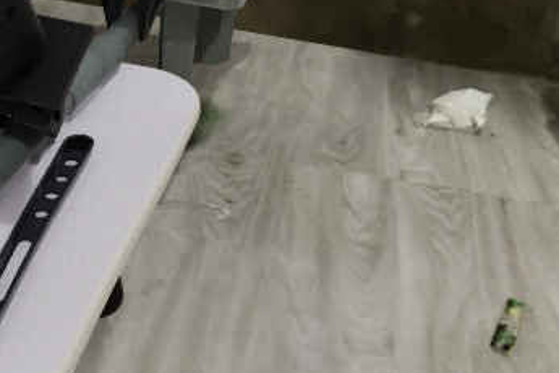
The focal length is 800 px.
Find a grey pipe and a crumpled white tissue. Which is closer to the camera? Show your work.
Grey pipe: at (122, 26), depth ~ 73.2 cm
Crumpled white tissue: at (460, 112), depth ~ 124.7 cm
Comparison: 73.2 < 124.7
Closer: grey pipe
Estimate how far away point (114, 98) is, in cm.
67.5
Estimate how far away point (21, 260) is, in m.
0.486
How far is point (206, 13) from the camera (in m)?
1.298
